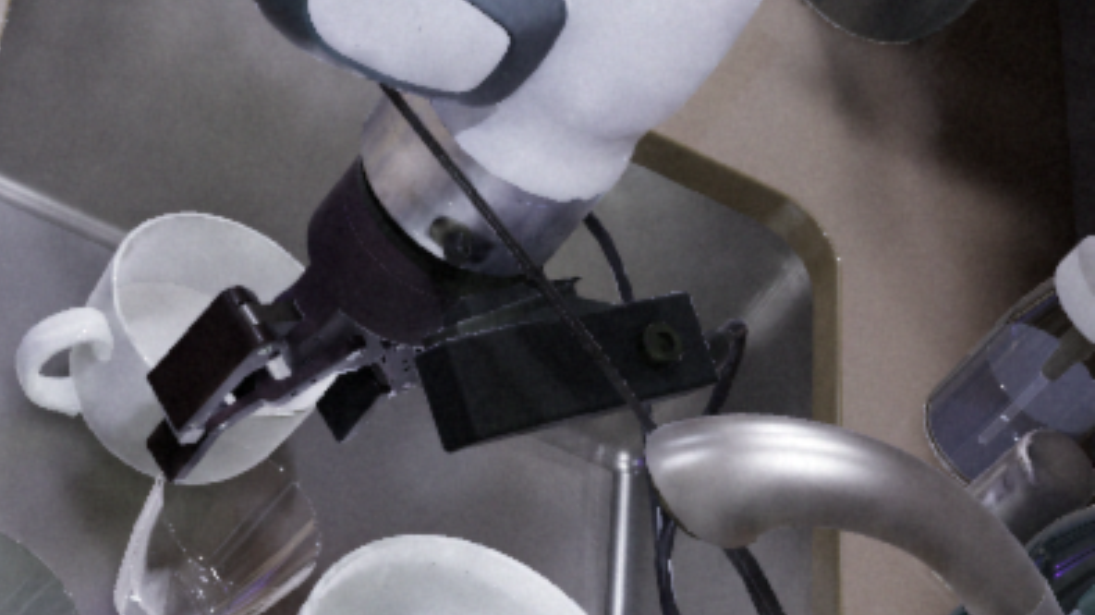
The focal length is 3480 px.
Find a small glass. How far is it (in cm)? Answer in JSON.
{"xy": [253, 547], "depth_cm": 148.7}
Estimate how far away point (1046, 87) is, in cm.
172.9
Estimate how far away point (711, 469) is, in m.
1.166
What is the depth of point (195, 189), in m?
1.595
